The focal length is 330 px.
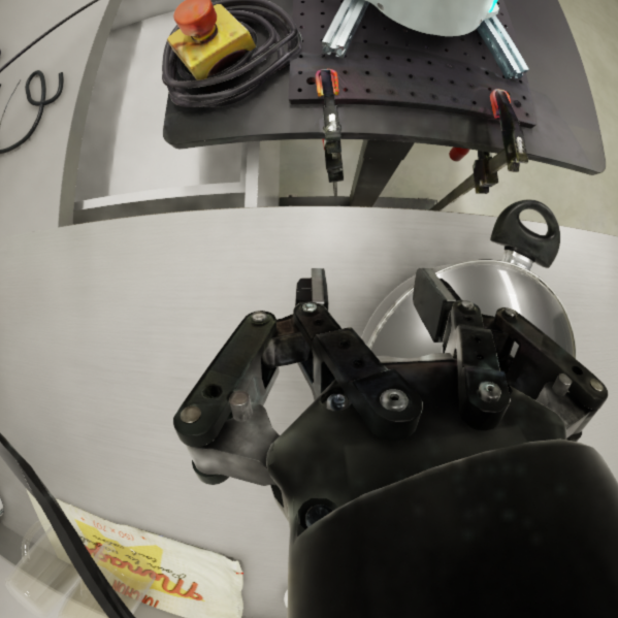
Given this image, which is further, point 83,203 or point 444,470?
point 83,203

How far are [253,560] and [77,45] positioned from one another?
3.189ft

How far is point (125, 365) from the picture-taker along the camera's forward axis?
415mm

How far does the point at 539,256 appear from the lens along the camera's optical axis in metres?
0.27

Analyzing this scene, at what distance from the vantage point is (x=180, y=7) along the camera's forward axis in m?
0.22

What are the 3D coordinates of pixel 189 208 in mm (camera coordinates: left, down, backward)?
(217, -181, -554)

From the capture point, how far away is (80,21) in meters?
0.35

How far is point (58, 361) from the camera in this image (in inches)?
16.69

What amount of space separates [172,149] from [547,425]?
0.69 meters

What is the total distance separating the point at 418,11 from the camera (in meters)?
0.24

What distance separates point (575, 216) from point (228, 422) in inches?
69.83

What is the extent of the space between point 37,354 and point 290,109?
21.40 inches

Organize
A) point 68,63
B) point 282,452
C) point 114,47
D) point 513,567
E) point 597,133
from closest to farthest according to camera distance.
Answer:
point 513,567, point 282,452, point 597,133, point 68,63, point 114,47

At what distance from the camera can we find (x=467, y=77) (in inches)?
11.60

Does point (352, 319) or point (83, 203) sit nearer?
point (352, 319)

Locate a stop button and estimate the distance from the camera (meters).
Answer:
(212, 51), 0.270 meters

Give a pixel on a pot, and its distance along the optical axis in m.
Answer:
[540, 251], 0.265 m

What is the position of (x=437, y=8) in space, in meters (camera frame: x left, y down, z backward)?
(-0.132, -0.311, -0.222)

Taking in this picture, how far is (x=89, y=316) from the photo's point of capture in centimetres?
41.0
